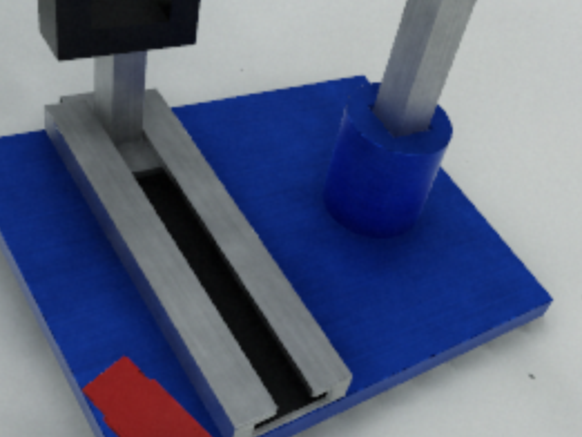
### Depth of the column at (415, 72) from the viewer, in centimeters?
24.1 cm

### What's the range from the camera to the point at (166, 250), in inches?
9.9 in

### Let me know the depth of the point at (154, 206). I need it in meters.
0.273 m

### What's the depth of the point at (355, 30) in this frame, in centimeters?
38.8 cm

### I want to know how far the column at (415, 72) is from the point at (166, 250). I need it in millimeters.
90 mm

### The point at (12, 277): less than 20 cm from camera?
no

